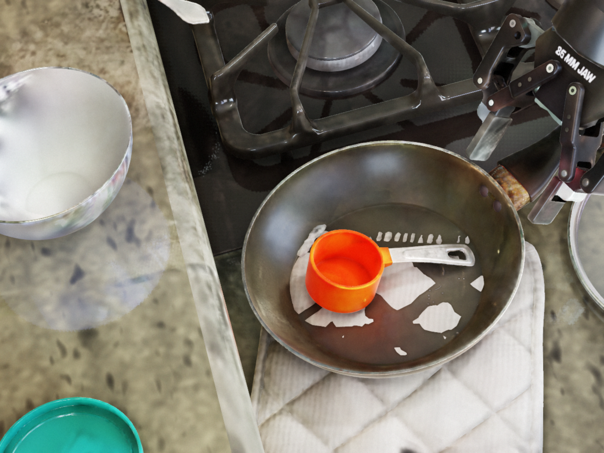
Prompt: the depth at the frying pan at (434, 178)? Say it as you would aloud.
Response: One hundred thirteen centimetres.

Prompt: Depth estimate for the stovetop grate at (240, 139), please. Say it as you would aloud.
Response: One hundred seventeen centimetres.

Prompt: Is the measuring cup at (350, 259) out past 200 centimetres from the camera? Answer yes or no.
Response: No.

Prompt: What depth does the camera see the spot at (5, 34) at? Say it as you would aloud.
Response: One hundred seven centimetres.

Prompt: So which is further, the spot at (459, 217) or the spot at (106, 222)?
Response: The spot at (459, 217).

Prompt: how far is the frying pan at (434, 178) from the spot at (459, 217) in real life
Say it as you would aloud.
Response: Four centimetres.

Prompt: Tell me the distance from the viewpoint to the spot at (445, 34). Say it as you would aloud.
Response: One hundred twenty-four centimetres.

